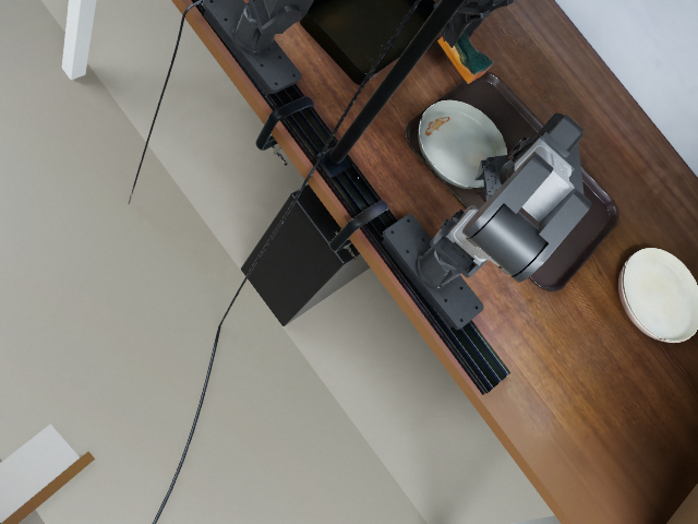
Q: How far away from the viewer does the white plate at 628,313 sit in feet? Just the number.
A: 4.6
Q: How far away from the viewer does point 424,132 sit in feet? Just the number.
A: 4.6
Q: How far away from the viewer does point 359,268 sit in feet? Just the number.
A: 6.3
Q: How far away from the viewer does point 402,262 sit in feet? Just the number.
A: 4.1
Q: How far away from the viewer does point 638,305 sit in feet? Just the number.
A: 4.7
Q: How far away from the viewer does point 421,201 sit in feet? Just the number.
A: 4.4
